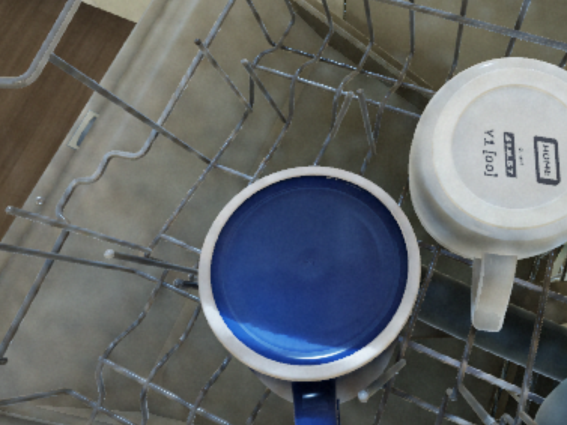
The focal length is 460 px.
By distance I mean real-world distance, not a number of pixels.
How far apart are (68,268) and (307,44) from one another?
0.28 meters

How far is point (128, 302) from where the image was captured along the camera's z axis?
15.57 inches

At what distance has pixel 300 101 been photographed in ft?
1.48

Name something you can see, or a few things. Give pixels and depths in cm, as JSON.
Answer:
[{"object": "dark blue mug", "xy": [325, 245], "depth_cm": 18.3}, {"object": "dishwasher rack", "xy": [554, 343], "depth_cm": 27.4}, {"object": "white mug", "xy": [509, 200], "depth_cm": 18.1}]

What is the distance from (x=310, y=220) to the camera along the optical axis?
0.19 metres

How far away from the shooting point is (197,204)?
41.1 centimetres

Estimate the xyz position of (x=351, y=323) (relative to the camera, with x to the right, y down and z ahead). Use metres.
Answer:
(0.026, 0.039, 0.169)

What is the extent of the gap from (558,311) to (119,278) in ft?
1.12

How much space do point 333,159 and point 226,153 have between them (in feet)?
0.37

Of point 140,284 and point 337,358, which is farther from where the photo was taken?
point 140,284

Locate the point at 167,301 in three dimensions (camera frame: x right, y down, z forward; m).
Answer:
(-0.091, 0.069, 0.411)

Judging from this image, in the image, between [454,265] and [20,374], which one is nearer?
[20,374]

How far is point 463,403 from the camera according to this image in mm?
548

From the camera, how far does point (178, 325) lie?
420mm

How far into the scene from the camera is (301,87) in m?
0.45

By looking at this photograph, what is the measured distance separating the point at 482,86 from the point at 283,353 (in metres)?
0.13

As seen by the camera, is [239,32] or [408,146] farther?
[408,146]

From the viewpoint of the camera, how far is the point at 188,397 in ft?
1.42
